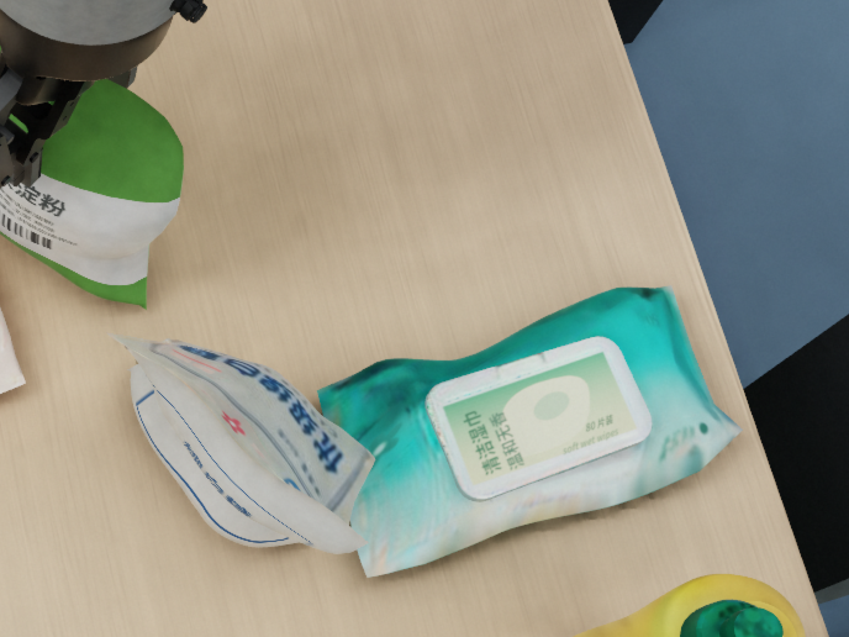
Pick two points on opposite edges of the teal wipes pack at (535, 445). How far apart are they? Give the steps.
Actual size ≈ 9.3 cm
Endpoints: (503, 339), (558, 516)
Apparent size = √((558 − 503)² + (516 − 339)²) = 185 px
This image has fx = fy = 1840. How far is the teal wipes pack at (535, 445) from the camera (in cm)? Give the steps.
Distance from the camera = focal length × actual size / apparent size = 1840 × 9.3 / 185 = 92.5 cm
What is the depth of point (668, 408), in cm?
93.5
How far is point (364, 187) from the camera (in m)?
1.008
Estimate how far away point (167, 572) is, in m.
0.909
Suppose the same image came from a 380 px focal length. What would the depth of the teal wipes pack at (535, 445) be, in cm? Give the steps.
Distance from the camera = focal length × actual size / apparent size = 380 × 9.3 / 185 = 19.1 cm
